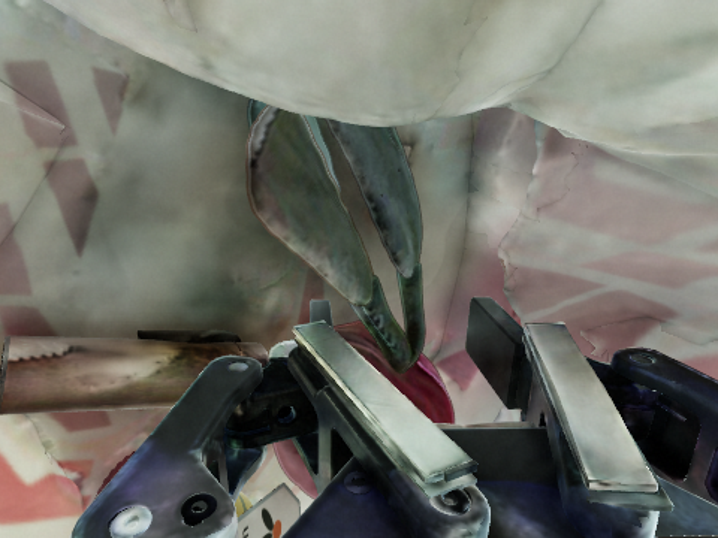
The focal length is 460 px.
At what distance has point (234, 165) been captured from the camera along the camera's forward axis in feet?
0.565

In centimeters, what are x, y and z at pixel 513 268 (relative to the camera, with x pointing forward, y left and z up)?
(15.3, -4.9, 0.0)

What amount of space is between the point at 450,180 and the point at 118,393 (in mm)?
179

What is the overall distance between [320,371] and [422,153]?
14.8 centimetres

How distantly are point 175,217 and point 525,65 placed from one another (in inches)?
4.99

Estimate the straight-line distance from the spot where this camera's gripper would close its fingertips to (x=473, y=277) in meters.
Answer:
0.100

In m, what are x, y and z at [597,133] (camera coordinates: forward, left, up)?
(0.093, -0.045, 0.026)

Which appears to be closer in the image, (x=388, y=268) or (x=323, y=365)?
(x=323, y=365)

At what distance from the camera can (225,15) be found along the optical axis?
0.076 metres

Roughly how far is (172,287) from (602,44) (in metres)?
0.151

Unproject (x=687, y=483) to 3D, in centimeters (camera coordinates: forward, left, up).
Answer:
(11.3, -7.4, -4.9)

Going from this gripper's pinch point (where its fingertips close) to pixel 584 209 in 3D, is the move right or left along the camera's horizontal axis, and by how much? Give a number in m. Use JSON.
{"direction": "right", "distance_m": 0.045}

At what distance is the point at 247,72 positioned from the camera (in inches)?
3.55

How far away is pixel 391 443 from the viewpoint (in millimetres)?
79

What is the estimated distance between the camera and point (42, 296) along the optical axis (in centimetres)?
14.7

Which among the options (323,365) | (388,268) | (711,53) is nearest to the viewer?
(711,53)

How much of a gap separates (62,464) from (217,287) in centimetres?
9.0

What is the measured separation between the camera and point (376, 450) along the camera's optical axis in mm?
81

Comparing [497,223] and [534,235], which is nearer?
[534,235]

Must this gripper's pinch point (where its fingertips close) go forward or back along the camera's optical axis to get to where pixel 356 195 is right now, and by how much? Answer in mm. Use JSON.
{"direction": "forward", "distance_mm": 36}

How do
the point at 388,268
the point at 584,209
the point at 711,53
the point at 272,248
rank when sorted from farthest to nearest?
the point at 388,268
the point at 272,248
the point at 584,209
the point at 711,53

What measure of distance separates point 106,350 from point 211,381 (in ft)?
0.215

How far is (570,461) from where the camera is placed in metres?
0.081

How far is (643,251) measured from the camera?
0.125 meters

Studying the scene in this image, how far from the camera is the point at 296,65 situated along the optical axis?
8.5 centimetres

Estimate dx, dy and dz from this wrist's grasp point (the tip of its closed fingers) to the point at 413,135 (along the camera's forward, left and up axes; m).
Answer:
(0.044, -0.011, 0.081)

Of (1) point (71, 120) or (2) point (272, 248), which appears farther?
(2) point (272, 248)
